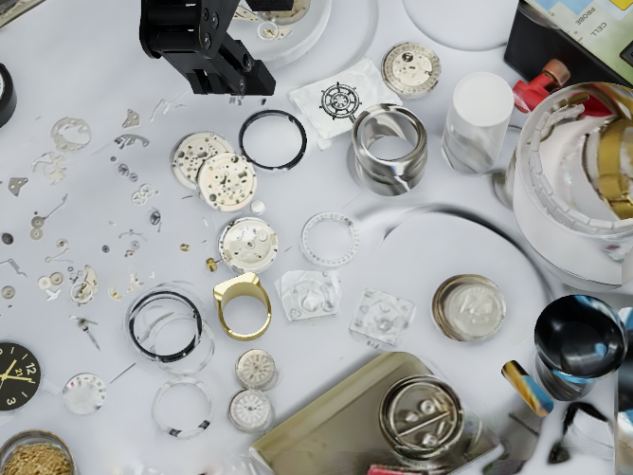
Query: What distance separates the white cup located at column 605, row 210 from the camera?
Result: 665 millimeters
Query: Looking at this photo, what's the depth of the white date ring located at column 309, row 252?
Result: 719 millimeters
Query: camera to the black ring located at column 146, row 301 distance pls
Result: 707 millimeters
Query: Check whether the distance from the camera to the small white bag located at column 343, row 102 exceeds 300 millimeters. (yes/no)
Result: yes
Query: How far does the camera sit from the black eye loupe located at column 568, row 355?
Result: 678 millimeters
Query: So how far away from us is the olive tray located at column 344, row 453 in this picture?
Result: 682 millimeters
